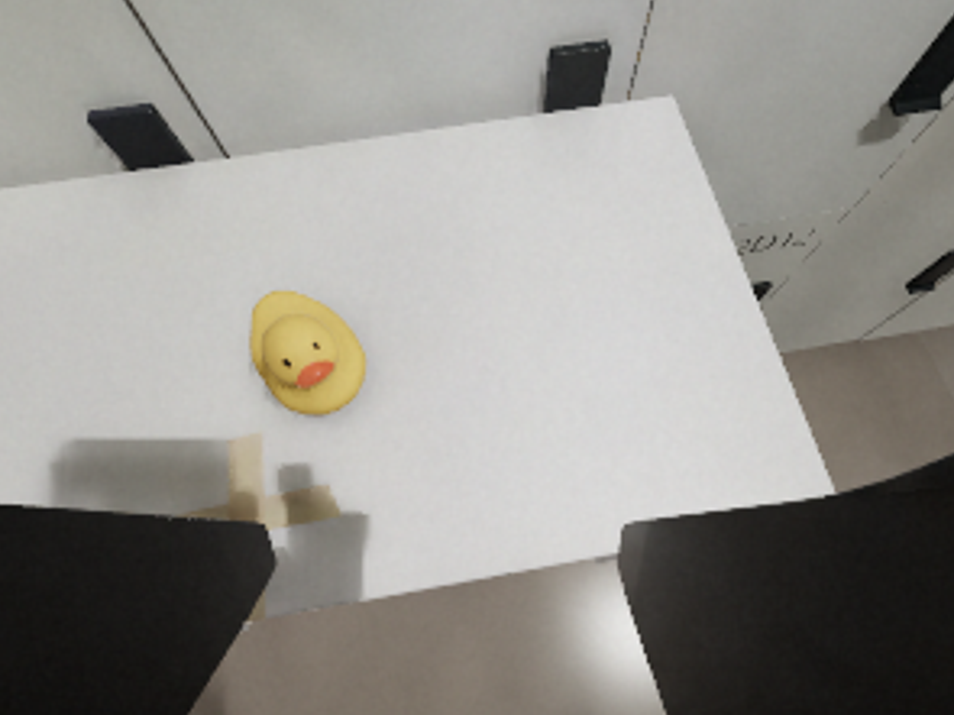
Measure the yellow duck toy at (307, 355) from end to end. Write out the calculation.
Physical size ~ 8.4 cm
Opposite edges: (307, 297), (307, 413)
Apparent size = 413 - 297 = 116 px
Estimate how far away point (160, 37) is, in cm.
35.2
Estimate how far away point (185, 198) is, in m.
0.422
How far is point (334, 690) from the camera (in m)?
0.970
